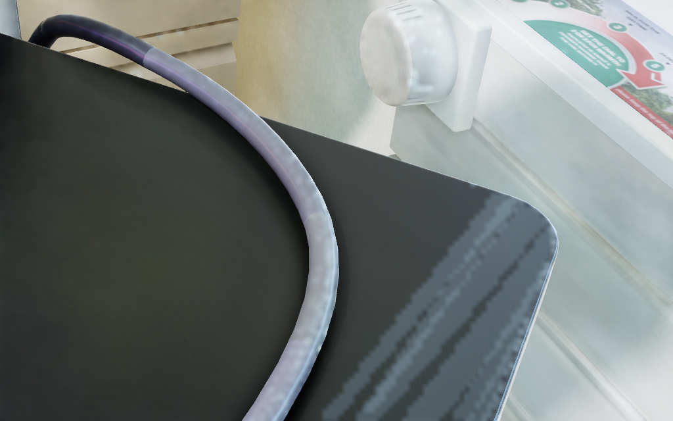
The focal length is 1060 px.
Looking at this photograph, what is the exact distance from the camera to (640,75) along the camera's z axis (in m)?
0.562

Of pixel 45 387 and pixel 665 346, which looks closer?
pixel 45 387

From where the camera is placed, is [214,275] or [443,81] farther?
[443,81]

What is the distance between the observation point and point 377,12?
0.626 m

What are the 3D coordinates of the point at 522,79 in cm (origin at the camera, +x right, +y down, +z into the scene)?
(10.4, -7.3, 59.1)

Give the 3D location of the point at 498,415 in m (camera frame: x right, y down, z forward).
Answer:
(0.029, 0.037, 0.192)

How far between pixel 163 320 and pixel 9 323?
28 millimetres

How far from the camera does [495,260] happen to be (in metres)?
0.224

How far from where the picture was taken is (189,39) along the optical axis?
100.3 cm

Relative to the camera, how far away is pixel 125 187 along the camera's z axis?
9.06 inches

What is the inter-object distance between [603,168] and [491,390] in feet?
1.230

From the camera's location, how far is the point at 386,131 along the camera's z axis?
1.003 m

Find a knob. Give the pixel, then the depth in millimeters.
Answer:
[413, 46], 607 millimeters

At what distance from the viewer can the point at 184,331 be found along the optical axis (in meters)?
0.199

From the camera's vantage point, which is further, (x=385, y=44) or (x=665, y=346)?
(x=385, y=44)

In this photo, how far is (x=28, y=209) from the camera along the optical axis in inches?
8.70

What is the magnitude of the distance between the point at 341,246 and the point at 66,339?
0.198ft

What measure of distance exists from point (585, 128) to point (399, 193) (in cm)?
33.9
